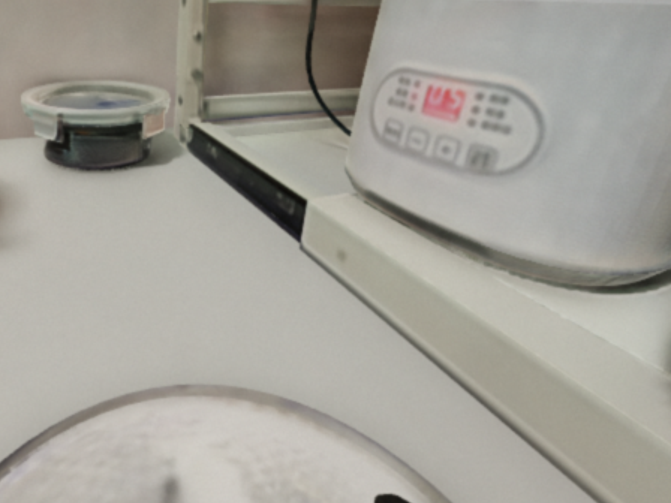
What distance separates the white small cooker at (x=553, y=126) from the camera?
244 mm

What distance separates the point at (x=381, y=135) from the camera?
298 mm

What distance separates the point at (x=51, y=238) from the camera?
269 mm

